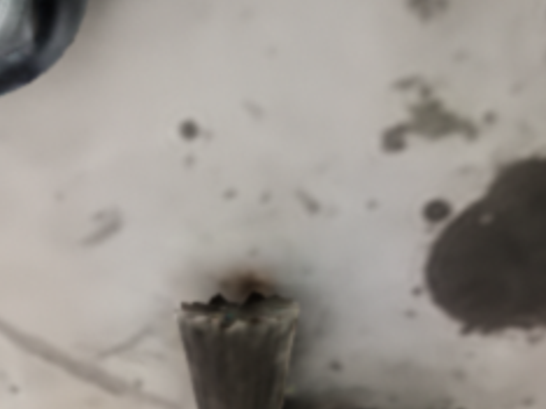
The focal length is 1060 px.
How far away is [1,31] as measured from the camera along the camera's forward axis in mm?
111

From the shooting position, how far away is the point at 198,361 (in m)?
0.141

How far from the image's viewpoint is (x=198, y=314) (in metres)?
0.139

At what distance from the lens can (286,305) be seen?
140mm

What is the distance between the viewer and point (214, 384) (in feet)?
0.469

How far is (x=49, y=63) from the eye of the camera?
11.9 cm

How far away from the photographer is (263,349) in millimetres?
140
